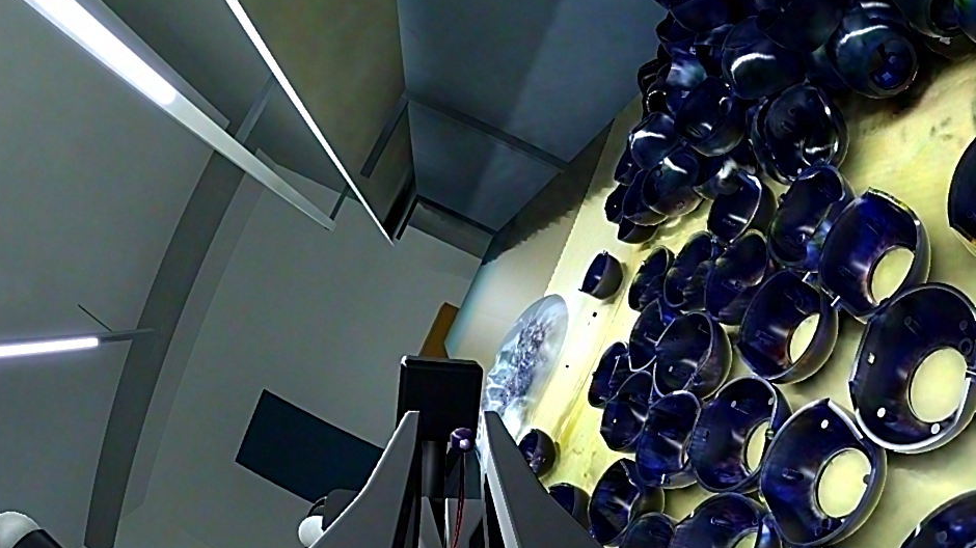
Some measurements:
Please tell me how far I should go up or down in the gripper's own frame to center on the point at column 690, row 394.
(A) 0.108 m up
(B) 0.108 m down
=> B
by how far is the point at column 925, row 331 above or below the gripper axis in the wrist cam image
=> 0.005 m up
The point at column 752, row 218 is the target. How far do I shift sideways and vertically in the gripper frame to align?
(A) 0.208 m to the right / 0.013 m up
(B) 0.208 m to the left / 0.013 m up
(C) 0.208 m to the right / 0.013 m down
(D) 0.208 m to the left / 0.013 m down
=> C
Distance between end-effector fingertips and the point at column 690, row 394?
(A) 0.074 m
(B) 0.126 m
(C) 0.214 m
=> C
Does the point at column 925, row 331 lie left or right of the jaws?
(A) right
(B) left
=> A
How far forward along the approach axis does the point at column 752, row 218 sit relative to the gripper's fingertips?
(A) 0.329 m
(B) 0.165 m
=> B
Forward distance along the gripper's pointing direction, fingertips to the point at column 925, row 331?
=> 0.010 m
